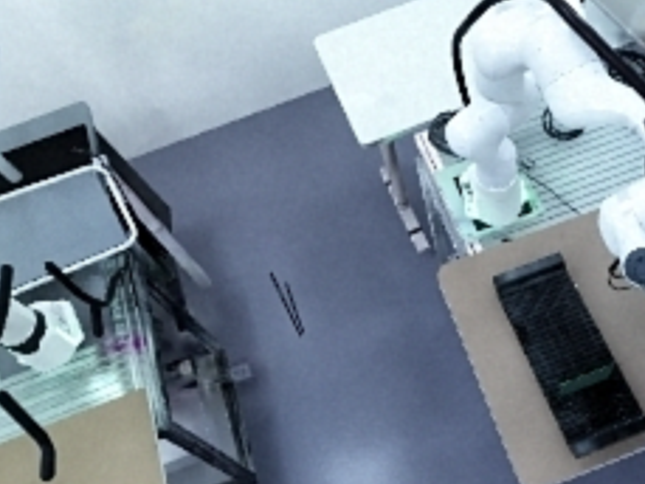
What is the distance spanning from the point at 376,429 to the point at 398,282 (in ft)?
2.17

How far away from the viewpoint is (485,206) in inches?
67.09

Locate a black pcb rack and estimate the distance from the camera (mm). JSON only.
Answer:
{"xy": [561, 341], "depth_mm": 1338}

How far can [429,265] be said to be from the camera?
2.70 m

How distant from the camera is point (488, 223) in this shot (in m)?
1.74

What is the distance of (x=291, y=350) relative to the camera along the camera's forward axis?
264.9cm

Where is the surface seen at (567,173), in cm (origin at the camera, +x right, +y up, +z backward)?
(72.0, 21.0, -179.4)

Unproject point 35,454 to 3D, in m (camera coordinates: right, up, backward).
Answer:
(-0.719, -0.552, -1.711)

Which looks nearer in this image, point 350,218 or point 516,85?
point 516,85

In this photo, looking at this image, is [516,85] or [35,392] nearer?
[516,85]

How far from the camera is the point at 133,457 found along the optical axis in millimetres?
1625

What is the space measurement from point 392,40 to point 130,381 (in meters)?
1.43

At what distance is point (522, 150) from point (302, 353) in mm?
1252

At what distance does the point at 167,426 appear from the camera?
1.77 m

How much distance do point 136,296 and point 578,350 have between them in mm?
1252

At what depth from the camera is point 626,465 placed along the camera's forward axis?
197.7 cm

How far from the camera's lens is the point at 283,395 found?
254.1 cm
